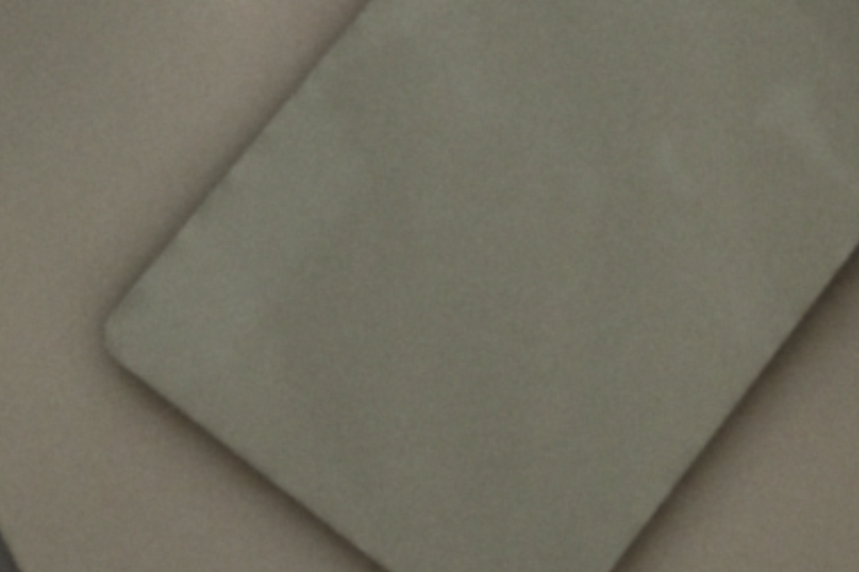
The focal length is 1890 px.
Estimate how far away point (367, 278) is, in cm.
79.5
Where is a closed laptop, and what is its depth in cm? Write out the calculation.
Location: (501, 300)
Edges: (327, 53), (751, 383)
Apparent size = sqrt((751 - 327)**2 + (383 - 53)**2) = 537 px
True size ~ 22.9 cm
Depth = focal length * true size / apparent size = 1890 * 22.9 / 537 = 80.6 cm
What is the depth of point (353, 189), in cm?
79.9
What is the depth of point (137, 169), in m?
0.81
